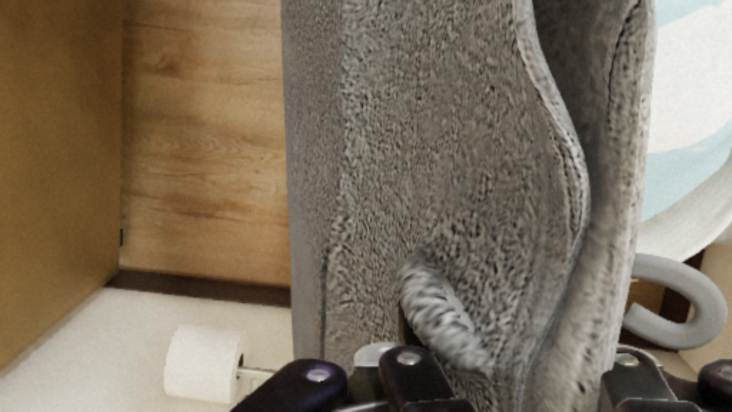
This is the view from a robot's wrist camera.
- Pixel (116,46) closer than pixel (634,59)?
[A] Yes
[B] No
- B
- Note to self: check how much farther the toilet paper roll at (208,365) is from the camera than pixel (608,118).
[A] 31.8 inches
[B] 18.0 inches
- A
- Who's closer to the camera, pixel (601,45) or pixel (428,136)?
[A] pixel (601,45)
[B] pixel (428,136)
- A
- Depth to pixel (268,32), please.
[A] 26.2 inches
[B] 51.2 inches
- B
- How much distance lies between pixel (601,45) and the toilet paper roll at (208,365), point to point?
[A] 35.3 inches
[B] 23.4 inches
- A
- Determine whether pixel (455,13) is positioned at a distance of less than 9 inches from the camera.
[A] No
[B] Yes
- B
